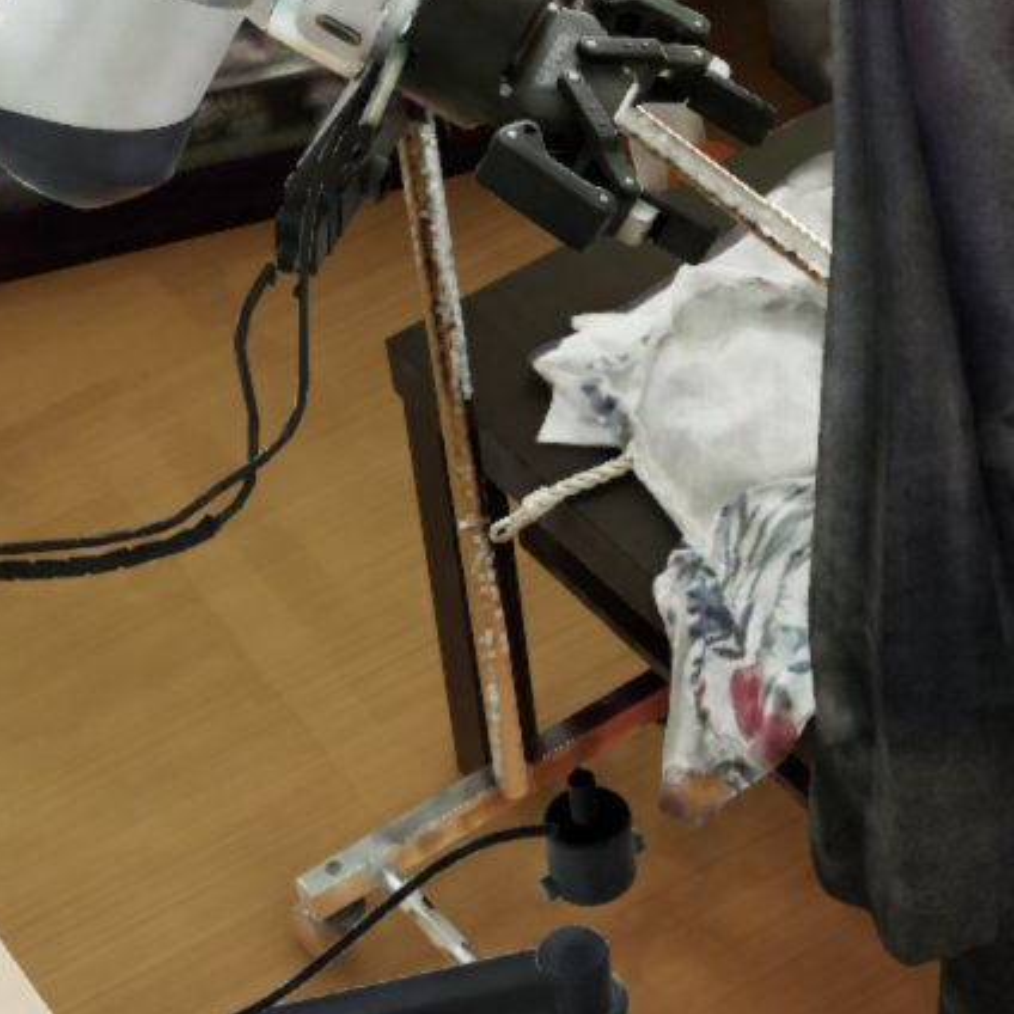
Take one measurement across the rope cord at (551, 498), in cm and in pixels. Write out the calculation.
Real span ≈ 10.6 cm
Edges: (490, 533), (628, 454)
Apparent span = √((628 − 490)² + (533 − 454)²) = 159 px
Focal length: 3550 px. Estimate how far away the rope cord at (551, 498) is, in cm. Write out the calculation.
Depth = focal length × real span ÷ apparent span = 3550 × 10.6 ÷ 159 = 236.7 cm
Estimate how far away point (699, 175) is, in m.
1.917
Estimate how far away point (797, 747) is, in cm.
223.9
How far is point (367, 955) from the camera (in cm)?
272.5
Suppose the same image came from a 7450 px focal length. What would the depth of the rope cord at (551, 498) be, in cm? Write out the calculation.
Depth = focal length × real span ÷ apparent span = 7450 × 10.6 ÷ 159 = 496.7 cm
